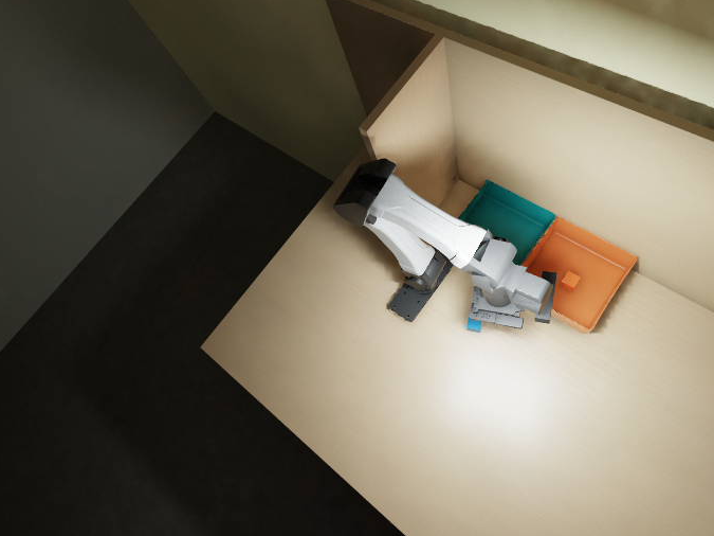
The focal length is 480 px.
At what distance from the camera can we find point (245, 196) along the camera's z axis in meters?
2.32

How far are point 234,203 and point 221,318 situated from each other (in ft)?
1.85

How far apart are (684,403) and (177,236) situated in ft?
6.88

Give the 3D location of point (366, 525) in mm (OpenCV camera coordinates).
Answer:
(33, 891, 1675)

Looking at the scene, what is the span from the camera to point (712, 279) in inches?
35.14

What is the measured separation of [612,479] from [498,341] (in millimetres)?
334

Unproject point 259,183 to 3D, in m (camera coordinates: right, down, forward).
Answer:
(-0.467, -0.404, 2.330)

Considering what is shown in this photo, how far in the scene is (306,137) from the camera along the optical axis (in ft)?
6.37

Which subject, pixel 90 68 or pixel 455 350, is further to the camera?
pixel 90 68

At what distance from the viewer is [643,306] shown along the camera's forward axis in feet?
3.33

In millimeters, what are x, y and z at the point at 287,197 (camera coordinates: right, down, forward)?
(-325, -329, 2261)

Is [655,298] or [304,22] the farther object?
[304,22]

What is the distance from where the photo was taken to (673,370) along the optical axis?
96.0 centimetres

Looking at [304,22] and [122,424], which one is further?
[122,424]

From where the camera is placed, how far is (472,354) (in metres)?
1.07

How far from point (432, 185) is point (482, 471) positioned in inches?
24.69

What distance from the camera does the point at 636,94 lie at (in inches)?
28.59

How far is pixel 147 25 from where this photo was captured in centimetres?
207.7

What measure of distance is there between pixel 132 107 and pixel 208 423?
4.724 ft

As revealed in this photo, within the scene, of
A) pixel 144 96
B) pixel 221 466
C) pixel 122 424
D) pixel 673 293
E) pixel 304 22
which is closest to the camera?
pixel 673 293

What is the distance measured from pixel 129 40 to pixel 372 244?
1571mm

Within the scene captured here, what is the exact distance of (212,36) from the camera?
1690mm

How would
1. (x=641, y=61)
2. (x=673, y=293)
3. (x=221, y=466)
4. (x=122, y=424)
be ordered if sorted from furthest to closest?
(x=122, y=424) > (x=221, y=466) > (x=673, y=293) > (x=641, y=61)
